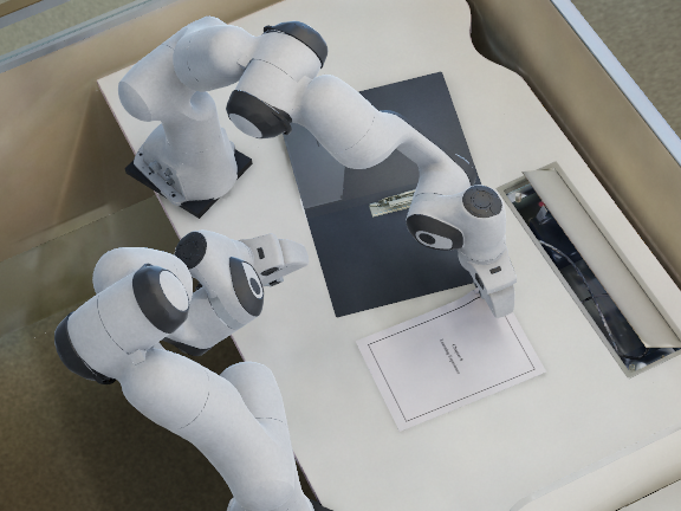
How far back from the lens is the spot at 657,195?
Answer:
~3.09 m
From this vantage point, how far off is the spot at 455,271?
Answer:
~3.17 m
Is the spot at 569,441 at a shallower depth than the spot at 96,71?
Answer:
Yes
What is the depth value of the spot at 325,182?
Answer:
~3.30 m
